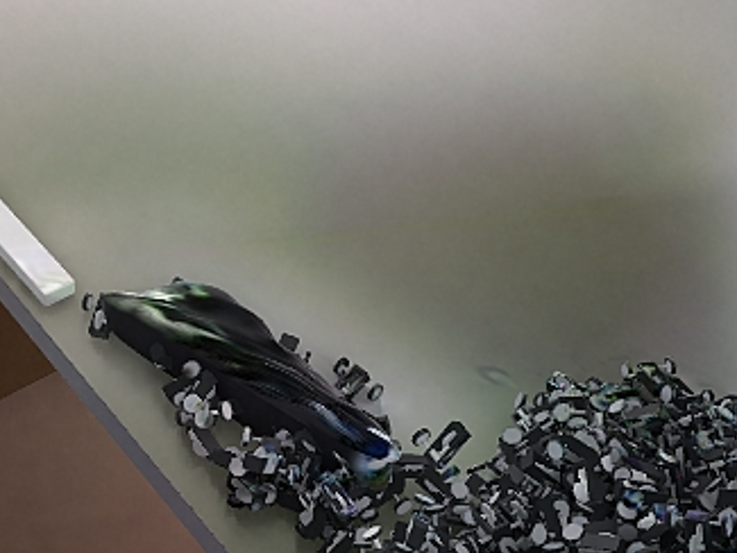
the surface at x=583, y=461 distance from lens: 85.0 centimetres
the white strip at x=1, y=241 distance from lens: 98.2 centimetres
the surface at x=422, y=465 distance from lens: 88.0 centimetres
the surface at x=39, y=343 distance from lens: 97.0 centimetres
